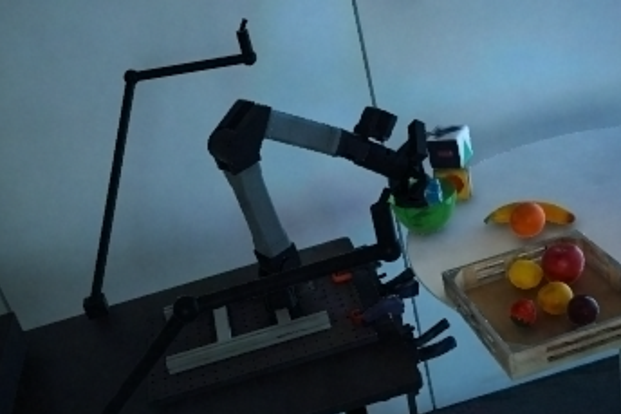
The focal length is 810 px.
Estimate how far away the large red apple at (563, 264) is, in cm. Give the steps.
True size ~ 7.4 cm
Endpoints: (541, 264), (584, 264)
Size in the image = 584 - 541 = 43 px
Depth = focal length * true size / size in the image = 810 * 7.4 / 43 = 139.4 cm
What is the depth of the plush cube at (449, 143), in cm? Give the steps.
True size ~ 9.9 cm
Endpoints: (449, 126), (449, 169)
Size in the image = 169 - 126 = 43 px
Depth = focal length * true size / size in the image = 810 * 9.9 / 43 = 186.5 cm
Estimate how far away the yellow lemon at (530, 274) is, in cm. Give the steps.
True size ~ 6.1 cm
Endpoints: (509, 274), (543, 274)
Size in the image = 543 - 509 = 34 px
Depth = focal length * true size / size in the image = 810 * 6.1 / 34 = 145.3 cm
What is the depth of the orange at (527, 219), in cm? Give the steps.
True size ~ 7.0 cm
Endpoints: (509, 219), (544, 219)
Size in the image = 544 - 509 = 35 px
Depth = focal length * true size / size in the image = 810 * 7.0 / 35 = 162.0 cm
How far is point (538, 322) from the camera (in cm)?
144.5
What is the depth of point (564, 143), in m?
2.06
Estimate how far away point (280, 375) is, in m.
1.54
